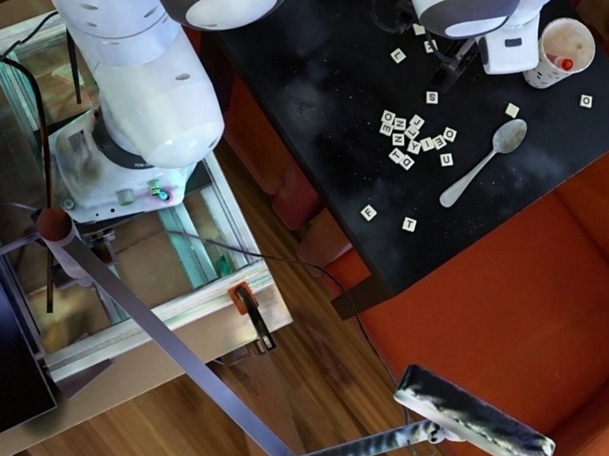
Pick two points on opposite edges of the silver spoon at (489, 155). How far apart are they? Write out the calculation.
Actual size ≈ 19.7 cm
Edges: (441, 204), (524, 121)
Size in pixels = √((524 - 441)² + (204 - 121)²) = 117 px
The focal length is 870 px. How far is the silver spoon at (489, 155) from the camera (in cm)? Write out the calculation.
Distance = focal length × actual size / size in pixels = 870 × 19.7 / 117 = 146.5 cm
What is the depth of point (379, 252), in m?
1.357
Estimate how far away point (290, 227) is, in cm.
196.2
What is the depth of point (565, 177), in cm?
143.2
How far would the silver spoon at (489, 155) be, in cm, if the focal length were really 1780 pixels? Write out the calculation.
Distance = focal length × actual size / size in pixels = 1780 × 19.7 / 117 = 299.7 cm
